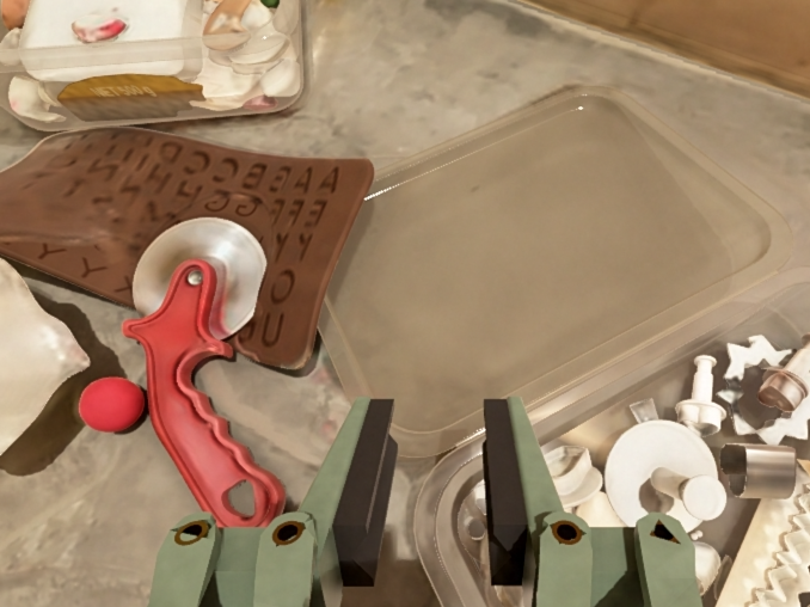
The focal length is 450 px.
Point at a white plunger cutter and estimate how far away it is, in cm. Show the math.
Location: (657, 449)
Edges: (607, 497), (714, 460)
Apparent size = sqrt((714 - 607)^2 + (497 - 460)^2) = 113 px
True size: about 5.5 cm
Distance = focal length * true size / apparent size = 450 * 5.5 / 113 = 21.9 cm
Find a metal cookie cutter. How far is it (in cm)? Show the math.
Location: (771, 471)
Edges: (756, 498), (758, 444)
Apparent size = sqrt((758 - 756)^2 + (498 - 444)^2) = 54 px
True size: about 2.5 cm
Distance = focal length * true size / apparent size = 450 * 2.5 / 54 = 20.8 cm
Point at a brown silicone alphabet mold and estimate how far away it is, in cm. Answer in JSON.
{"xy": [80, 218], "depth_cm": 23.8}
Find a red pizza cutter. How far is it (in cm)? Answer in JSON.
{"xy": [216, 295], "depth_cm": 23.4}
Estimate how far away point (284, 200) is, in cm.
25.0
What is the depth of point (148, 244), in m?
0.25
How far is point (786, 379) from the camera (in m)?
0.21
